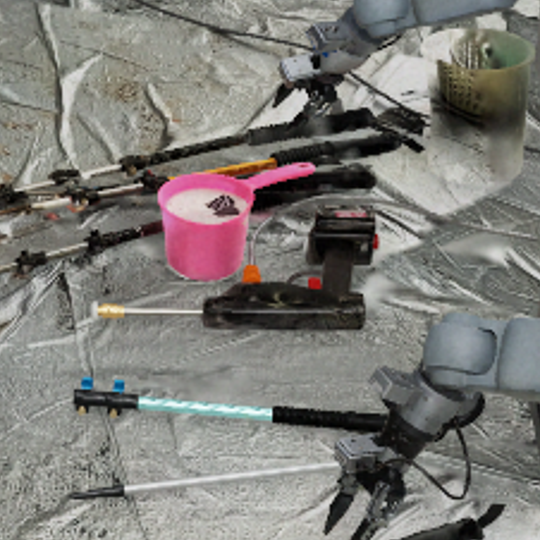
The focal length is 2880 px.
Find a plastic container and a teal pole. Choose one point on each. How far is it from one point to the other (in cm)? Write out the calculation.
Plastic container: at (479, 80), depth ≈ 458.6 cm
Teal pole: at (113, 405), depth ≈ 403.3 cm
Difference in the image plane ≈ 69.1 cm
Depth difference = 458.6 − 403.3 = 55.3 cm
Straight-line distance = √(difference in the image plane² + depth difference²) = √(69.1² + 55.3²) = 88.5 cm
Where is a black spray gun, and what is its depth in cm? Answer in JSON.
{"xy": [323, 307], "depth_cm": 426.6}
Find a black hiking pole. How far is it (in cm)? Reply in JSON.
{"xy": [326, 125], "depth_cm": 477.7}
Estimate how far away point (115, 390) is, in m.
4.081
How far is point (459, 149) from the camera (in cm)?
465.7
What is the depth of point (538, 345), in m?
3.573
